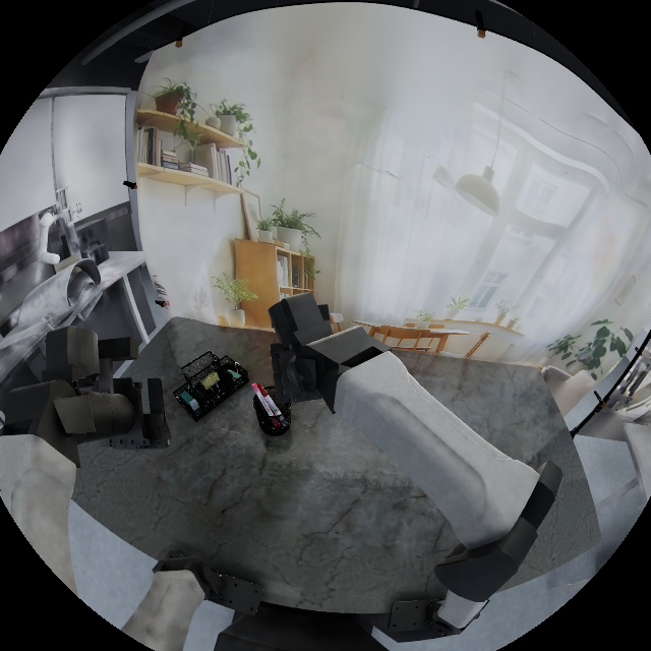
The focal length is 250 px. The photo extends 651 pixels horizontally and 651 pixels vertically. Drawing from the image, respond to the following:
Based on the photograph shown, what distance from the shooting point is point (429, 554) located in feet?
1.133

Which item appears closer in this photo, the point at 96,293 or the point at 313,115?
the point at 313,115

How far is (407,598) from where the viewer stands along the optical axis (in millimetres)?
267

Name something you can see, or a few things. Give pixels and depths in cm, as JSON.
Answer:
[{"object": "black mesh desk organizer", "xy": [221, 370], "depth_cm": 68.0}]

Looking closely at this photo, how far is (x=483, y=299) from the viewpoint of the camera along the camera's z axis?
0.676m

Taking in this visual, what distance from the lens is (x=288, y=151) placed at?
0.489 metres

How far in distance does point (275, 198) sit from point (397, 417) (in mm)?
578

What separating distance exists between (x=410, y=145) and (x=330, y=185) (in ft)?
0.705

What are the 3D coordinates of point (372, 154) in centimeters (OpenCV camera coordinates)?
(10.6, -38.4, 47.1)

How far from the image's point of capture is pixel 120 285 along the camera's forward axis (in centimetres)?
144.8

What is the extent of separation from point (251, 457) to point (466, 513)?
1.705 ft

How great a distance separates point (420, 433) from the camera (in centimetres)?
16.1

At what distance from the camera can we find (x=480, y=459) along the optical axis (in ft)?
0.449

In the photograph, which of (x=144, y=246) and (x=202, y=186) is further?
(x=144, y=246)

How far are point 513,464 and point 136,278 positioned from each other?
2.266 m

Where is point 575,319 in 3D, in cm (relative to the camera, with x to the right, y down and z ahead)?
(92.4, -2.1, 61.2)

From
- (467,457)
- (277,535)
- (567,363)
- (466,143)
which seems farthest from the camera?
(567,363)

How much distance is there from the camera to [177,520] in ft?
1.191
